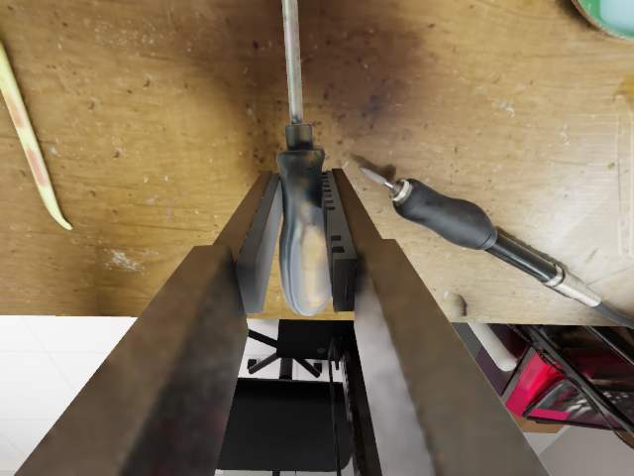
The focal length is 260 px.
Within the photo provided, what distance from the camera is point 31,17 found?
0.114 meters

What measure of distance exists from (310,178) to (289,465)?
1213 mm

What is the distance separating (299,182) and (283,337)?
2.654ft

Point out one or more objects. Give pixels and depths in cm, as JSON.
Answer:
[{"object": "screwdriver", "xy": [298, 165], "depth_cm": 7.7}, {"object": "black cable", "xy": [611, 313], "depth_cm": 20.1}]

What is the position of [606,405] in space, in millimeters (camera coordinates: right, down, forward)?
(592, 341, 541)

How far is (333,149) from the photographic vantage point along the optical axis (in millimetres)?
145

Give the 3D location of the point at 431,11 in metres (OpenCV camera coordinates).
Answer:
(0.051, -0.101, 0.118)

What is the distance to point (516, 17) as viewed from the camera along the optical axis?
0.393ft

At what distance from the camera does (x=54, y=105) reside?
0.429ft

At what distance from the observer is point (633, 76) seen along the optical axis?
0.436ft

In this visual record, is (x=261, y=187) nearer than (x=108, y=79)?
Yes

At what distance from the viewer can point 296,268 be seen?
88 mm

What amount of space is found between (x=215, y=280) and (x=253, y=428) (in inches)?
39.48

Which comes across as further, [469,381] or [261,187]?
[261,187]

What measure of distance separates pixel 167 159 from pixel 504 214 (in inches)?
8.04

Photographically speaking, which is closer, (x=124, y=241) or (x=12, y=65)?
(x=12, y=65)

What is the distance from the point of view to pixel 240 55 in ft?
0.404

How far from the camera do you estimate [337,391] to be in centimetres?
79.5
